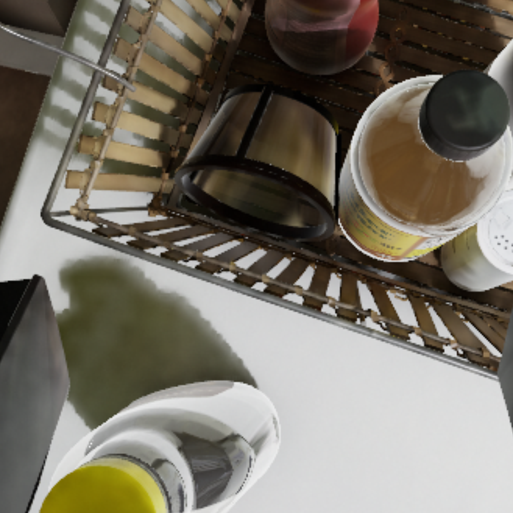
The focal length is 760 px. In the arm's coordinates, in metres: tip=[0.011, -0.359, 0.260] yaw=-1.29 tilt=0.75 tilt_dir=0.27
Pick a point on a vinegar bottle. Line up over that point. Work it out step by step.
Vinegar bottle: pixel (390, 180)
Going straight down, the gripper lands at: (278, 344)
Offset right in the picture: about 0.045 m
Offset up in the picture: about 0.063 m
Picture right, in the arm's axes = (cos(yaw), sin(yaw)) = (cos(-1.29), sin(-1.29)) = (0.277, -0.961)
Picture up, in the arm's axes = (-sin(yaw), cos(yaw)) = (0.961, 0.277)
Move = offset right * picture right + offset up * picture up = 0.045 * (0.277, -0.961) + 0.063 * (0.961, 0.277) = (0.073, -0.026) m
New position = tip + move = (0.011, -0.359) + (0.073, -0.026) = (0.084, -0.385) m
Length of the move = sqrt(0.073^2 + (-0.026)^2) = 0.077 m
Lined up to begin with (within 0.02 m)? 0.077 >= 0.02, so no
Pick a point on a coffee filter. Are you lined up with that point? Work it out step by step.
Coffee filter: pixel (240, 178)
Going straight down, the gripper lands at: (278, 344)
Offset right in the picture: about -0.022 m
Offset up in the picture: about 0.097 m
Picture right, in the arm's axes = (cos(yaw), sin(yaw)) = (cos(-1.29), sin(-1.29)) = (0.277, -0.961)
Picture up, in the arm's axes = (-sin(yaw), cos(yaw)) = (0.961, 0.277)
Move = offset right * picture right + offset up * picture up = -0.022 * (0.277, -0.961) + 0.097 * (0.961, 0.277) = (0.087, 0.048) m
New position = tip + move = (0.011, -0.359) + (0.087, 0.048) = (0.098, -0.311) m
Length of the move = sqrt(0.087^2 + 0.048^2) = 0.099 m
Lined up (within 0.02 m)? 0.099 >= 0.02, so no
